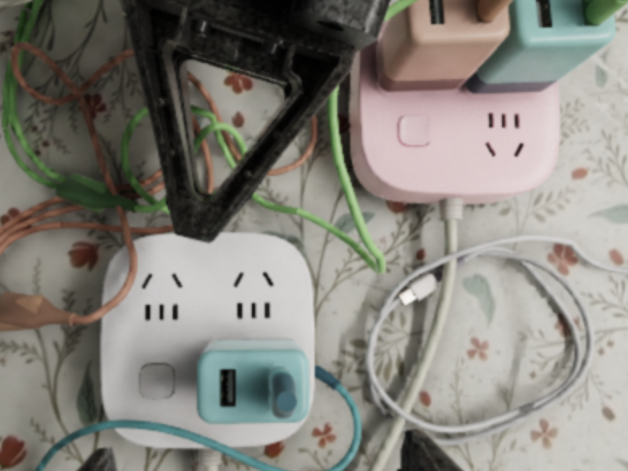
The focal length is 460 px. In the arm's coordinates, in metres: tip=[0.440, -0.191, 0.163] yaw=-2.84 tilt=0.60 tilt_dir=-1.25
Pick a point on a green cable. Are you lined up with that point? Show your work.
Green cable: pixel (83, 186)
Going straight down, the gripper lands at: (259, 395)
Error right in the picture ≈ -0.085 m
Error up in the picture ≈ 0.093 m
Picture right, in the arm's axes = (cos(yaw), sin(yaw)) = (cos(-2.84), sin(-2.84)) = (-0.955, -0.297)
Picture up, in the arm's axes = (-sin(yaw), cos(yaw)) = (0.297, -0.955)
Move = error right * picture right + error up * picture up = -0.085 * (-0.955, -0.297) + 0.093 * (0.297, -0.955) = (0.109, -0.064) m
Target = tip + move = (0.440, -0.191) + (0.109, -0.064) = (0.549, -0.255) m
Length of the move = sqrt(0.109^2 + (-0.064)^2) = 0.126 m
Lined up (within 0.02 m)? 0.126 >= 0.02, so no
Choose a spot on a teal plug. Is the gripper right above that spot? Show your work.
Teal plug: pixel (281, 387)
Going straight down, the gripper lands at: (259, 395)
Error right in the picture ≈ 0.007 m
Error up in the picture ≈ 0.007 m
Picture right, in the arm's axes = (cos(yaw), sin(yaw)) = (cos(-2.84), sin(-2.84)) = (-0.955, -0.297)
Picture up, in the arm's axes = (-sin(yaw), cos(yaw)) = (0.297, -0.955)
Move = error right * picture right + error up * picture up = 0.007 * (-0.955, -0.297) + 0.007 * (0.297, -0.955) = (-0.005, -0.009) m
Target = tip + move = (0.440, -0.191) + (-0.005, -0.009) = (0.435, -0.200) m
Length of the move = sqrt((-0.005)^2 + (-0.009)^2) = 0.010 m
Lined up (within 0.02 m)? 0.010 < 0.02, so yes
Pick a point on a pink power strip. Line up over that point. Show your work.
Pink power strip: pixel (467, 134)
Going straight down, the gripper lands at: (259, 395)
Error right in the picture ≈ 0.104 m
Error up in the picture ≈ 0.110 m
Picture right, in the arm's axes = (cos(yaw), sin(yaw)) = (cos(-2.84), sin(-2.84)) = (-0.955, -0.297)
Picture up, in the arm's axes = (-sin(yaw), cos(yaw)) = (0.297, -0.955)
Move = error right * picture right + error up * picture up = 0.104 * (-0.955, -0.297) + 0.110 * (0.297, -0.955) = (-0.067, -0.136) m
Target = tip + move = (0.440, -0.191) + (-0.067, -0.136) = (0.373, -0.327) m
Length of the move = sqrt((-0.067)^2 + (-0.136)^2) = 0.152 m
Already lined up (within 0.02 m)? 0.152 >= 0.02, so no
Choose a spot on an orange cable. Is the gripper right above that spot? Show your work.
Orange cable: pixel (42, 312)
Going straight down, the gripper lands at: (259, 395)
Error right in the picture ≈ -0.092 m
Error up in the picture ≈ 0.031 m
Picture right, in the arm's axes = (cos(yaw), sin(yaw)) = (cos(-2.84), sin(-2.84)) = (-0.955, -0.297)
Picture up, in the arm's axes = (-sin(yaw), cos(yaw)) = (0.297, -0.955)
Move = error right * picture right + error up * picture up = -0.092 * (-0.955, -0.297) + 0.031 * (0.297, -0.955) = (0.097, -0.002) m
Target = tip + move = (0.440, -0.191) + (0.097, -0.002) = (0.537, -0.193) m
Length of the move = sqrt(0.097^2 + (-0.002)^2) = 0.097 m
Lined up (within 0.02 m)? 0.097 >= 0.02, so no
